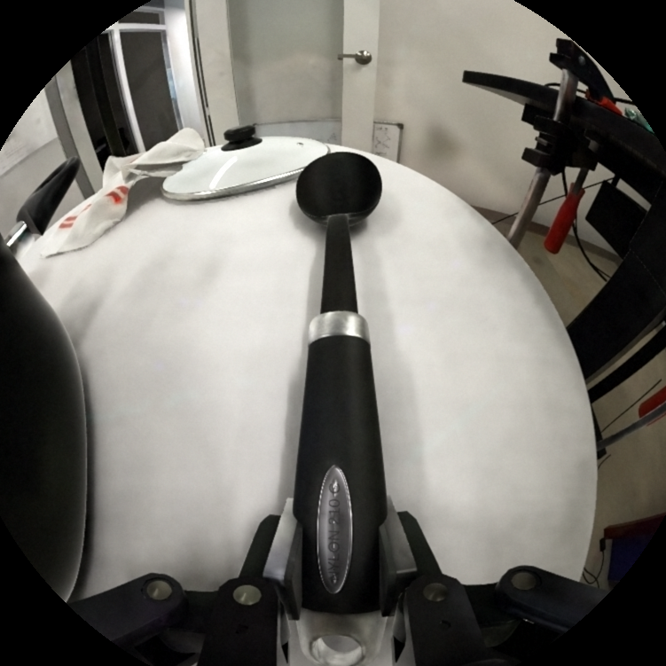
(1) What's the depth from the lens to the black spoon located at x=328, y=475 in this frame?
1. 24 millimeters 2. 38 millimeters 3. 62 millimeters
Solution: 3.
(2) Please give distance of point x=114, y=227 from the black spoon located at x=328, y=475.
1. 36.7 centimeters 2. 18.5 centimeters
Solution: 1.
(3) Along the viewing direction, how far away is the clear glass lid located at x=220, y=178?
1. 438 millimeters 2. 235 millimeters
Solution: 2.
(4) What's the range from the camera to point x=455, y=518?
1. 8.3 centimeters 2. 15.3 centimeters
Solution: 1.
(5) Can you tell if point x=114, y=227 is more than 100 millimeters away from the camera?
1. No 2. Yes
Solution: 2.
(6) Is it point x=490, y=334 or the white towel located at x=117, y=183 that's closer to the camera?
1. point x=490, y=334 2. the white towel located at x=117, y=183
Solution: 1.
